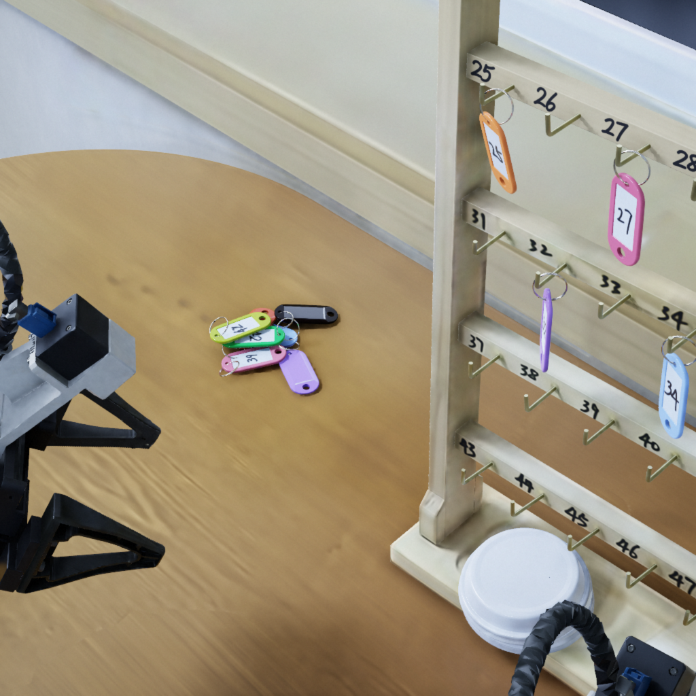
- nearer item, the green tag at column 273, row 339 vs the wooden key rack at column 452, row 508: The wooden key rack.
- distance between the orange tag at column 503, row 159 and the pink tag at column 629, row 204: 7.4 cm.
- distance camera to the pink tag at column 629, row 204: 65.9 cm.
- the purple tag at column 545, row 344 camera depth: 74.0 cm.
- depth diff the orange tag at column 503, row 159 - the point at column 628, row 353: -33.5 cm.
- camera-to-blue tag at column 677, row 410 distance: 70.3 cm.
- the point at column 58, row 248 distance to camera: 121.2 cm.
